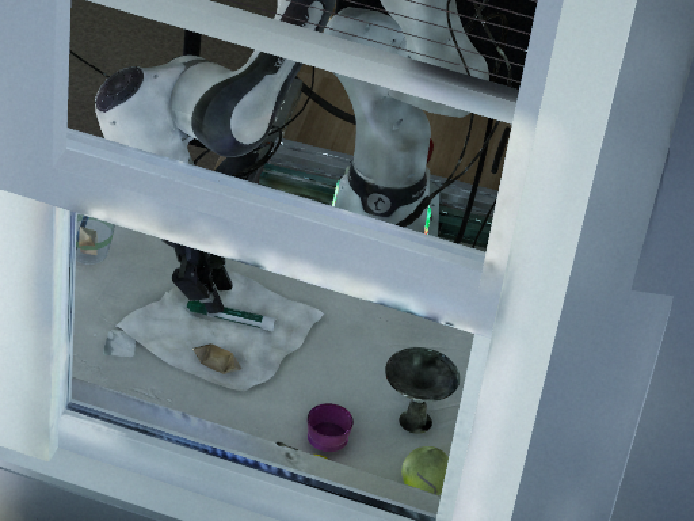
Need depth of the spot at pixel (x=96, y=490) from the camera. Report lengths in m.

2.41 m

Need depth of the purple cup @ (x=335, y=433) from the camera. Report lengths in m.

2.62 m

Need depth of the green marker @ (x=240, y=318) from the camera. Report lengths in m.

2.75 m

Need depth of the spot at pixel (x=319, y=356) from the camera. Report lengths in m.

2.73 m

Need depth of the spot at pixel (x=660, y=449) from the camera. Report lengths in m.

2.08 m

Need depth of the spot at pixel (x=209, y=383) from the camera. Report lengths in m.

2.67 m

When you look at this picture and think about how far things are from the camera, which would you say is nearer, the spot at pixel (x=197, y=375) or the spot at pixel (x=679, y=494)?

the spot at pixel (x=679, y=494)

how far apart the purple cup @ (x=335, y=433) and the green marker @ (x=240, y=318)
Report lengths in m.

0.23 m

